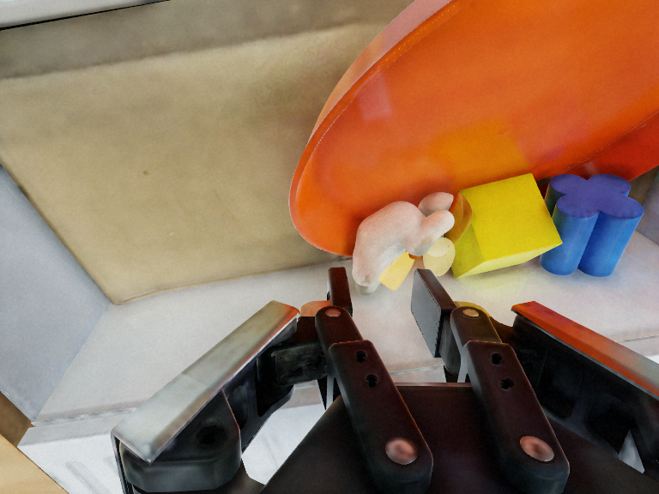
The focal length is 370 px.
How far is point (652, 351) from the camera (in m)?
0.155
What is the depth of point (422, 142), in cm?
14.8
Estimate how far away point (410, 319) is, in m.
0.188
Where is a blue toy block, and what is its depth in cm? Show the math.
Position in the image: (600, 227)
Opposite edges: (588, 275), (596, 175)
Apparent span = sqrt((596 - 588)**2 + (275 - 175)**2) = 100 px
Real span ~ 5.2 cm
Distance from the camera = focal length * real span / apparent span = 370 * 5.2 / 100 = 19.2 cm
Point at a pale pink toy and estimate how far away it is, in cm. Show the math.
Position in the image: (414, 235)
Opposite edges: (352, 255), (467, 229)
Apparent span = sqrt((467 - 352)**2 + (255 - 229)**2) = 118 px
Real span ~ 5.8 cm
Distance from the camera = focal length * real span / apparent span = 370 * 5.8 / 118 = 18.2 cm
